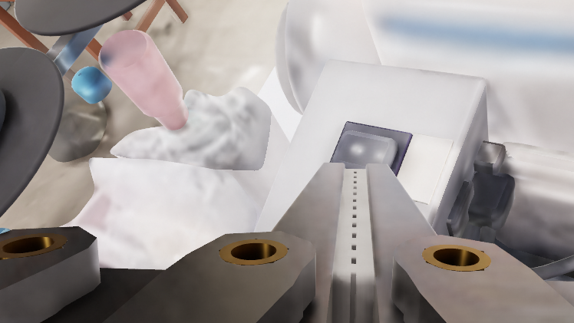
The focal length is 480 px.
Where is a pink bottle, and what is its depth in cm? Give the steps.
Pixel: (151, 79)
Edges: (110, 36), (187, 119)
Apparent size = √((187 - 110)² + (119 - 36)²) = 113 px
Physical size ≈ 7.5 cm
Depth = focal length · physical size / apparent size = 480 · 7.5 / 113 = 31.9 cm
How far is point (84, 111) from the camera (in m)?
1.771
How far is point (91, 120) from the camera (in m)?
1.758
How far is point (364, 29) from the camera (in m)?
0.192
